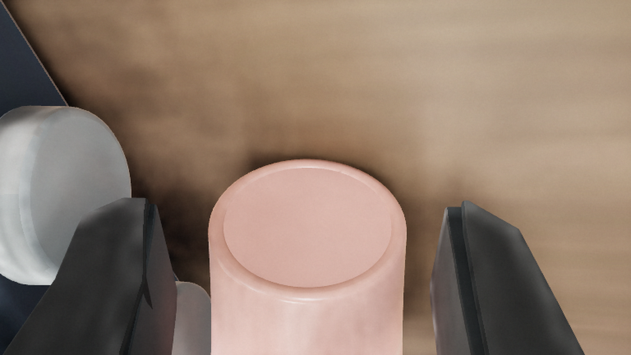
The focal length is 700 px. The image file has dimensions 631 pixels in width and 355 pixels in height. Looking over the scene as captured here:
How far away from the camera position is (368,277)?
10.7cm

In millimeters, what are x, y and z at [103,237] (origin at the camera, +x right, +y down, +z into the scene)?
(-30, 9, 100)

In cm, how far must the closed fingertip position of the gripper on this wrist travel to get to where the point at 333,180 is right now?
1.6

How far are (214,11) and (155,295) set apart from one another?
4.5 cm

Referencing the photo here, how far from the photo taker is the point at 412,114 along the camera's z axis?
4.55 inches

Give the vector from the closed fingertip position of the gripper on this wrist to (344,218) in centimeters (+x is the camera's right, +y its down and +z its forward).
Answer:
(0.8, -0.4, 0.3)

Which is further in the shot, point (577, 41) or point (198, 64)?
point (198, 64)

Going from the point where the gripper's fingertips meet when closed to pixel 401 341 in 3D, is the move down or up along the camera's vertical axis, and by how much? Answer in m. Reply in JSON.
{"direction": "down", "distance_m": 0.020}

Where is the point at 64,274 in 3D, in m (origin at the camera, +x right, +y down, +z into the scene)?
(-0.034, 0.013, 0.095)

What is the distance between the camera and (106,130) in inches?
4.73

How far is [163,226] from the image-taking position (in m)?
0.158

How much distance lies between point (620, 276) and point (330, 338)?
58mm

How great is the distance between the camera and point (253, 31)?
0.368ft

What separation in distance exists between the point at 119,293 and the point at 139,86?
47 mm

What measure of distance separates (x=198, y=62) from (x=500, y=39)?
5.0cm

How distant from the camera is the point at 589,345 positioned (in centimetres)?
14.7

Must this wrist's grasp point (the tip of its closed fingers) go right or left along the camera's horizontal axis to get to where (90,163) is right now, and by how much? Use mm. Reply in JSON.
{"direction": "left", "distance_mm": 34}

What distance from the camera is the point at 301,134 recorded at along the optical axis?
126 mm

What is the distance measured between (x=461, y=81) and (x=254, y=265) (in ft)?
0.140

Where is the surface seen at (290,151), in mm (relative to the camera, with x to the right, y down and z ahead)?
(-5, -5, 130)

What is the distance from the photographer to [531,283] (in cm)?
9.4

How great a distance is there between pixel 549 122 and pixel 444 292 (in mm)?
31

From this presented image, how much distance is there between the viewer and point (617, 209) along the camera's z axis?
0.118 m
